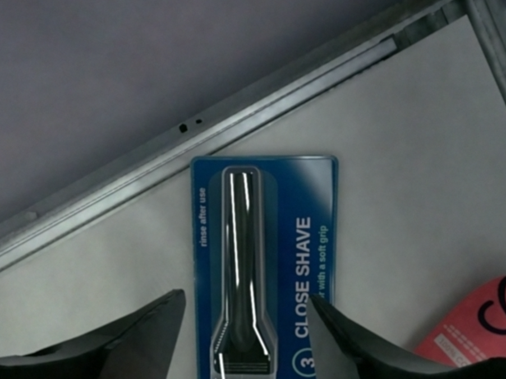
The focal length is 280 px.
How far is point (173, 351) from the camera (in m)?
0.130
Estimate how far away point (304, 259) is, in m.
0.201
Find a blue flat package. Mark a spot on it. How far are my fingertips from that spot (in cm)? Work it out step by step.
Where the fingertips would meet: at (245, 288), depth ≈ 14.2 cm
Blue flat package: at (273, 244), depth ≈ 20.0 cm
Ahead = object depth - fingertip depth = 20.0 - 14.2 = 5.8 cm
Right of the fingertips ≈ 1.8 cm
Down from the fingertips ≈ -1.7 cm
Total distance = sqrt(ahead^2 + right^2 + down^2) = sqrt(5.8^2 + 1.8^2 + (-1.7)^2) = 6.3 cm
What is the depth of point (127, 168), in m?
0.247
